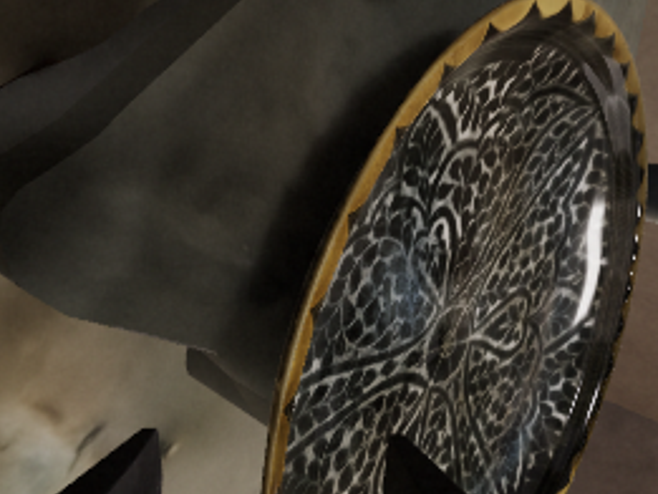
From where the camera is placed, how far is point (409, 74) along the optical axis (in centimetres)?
22.2

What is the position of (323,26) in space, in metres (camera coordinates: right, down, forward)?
(-0.002, -0.066, 0.186)

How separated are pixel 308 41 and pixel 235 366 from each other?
111 millimetres

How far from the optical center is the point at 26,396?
0.39 metres

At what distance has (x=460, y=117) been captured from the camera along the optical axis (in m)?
0.22

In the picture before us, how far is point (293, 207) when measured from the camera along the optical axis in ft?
0.62

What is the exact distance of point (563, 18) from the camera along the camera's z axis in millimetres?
214

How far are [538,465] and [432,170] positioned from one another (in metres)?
0.21

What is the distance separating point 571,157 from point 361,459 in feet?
0.58

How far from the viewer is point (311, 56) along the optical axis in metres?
0.18

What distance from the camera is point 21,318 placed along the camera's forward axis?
372 millimetres

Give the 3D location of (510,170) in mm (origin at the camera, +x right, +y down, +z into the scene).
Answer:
(78, -33, 269)

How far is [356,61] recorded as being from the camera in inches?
7.86

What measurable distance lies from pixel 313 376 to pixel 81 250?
0.09m

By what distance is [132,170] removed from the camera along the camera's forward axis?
0.15m

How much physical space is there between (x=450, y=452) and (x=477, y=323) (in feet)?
0.21

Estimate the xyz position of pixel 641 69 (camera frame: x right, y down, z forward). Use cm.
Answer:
(68.8, -38.9, 141.1)
